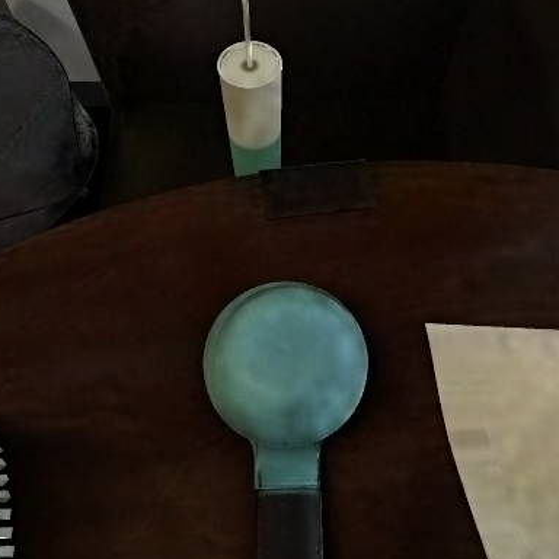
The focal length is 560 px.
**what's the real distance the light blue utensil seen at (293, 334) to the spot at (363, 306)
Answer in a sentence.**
My estimate is 5.6 cm.

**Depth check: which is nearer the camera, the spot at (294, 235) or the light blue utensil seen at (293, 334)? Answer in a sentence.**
The light blue utensil seen at (293, 334) is closer to the camera.

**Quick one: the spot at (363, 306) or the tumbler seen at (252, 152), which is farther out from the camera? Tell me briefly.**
Probably the tumbler seen at (252, 152).

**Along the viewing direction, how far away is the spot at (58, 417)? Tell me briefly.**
21.2 cm or so.

